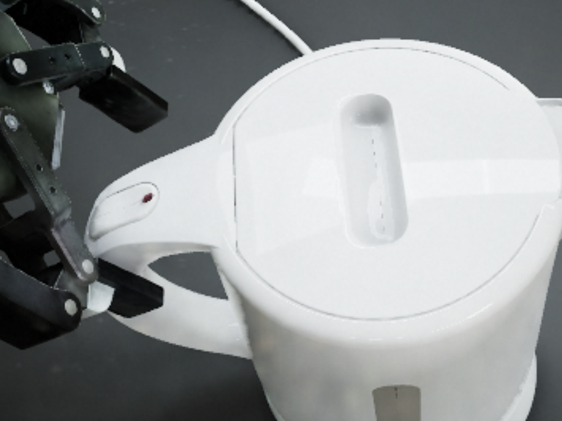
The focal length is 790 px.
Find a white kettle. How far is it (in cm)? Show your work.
Position in the image: (304, 193)
Edges: (199, 141), (539, 324)
Span in the image = √((539 - 199)² + (324 - 141)²) = 386 px
Physical span ≈ 13.4 cm
Distance = focal length × physical span / span in the image = 790 × 13.4 / 386 = 27.4 cm
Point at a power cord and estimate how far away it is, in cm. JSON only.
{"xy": [279, 27], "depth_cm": 54.3}
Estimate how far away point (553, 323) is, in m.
0.403
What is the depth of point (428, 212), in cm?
25.2
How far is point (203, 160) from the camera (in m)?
0.289
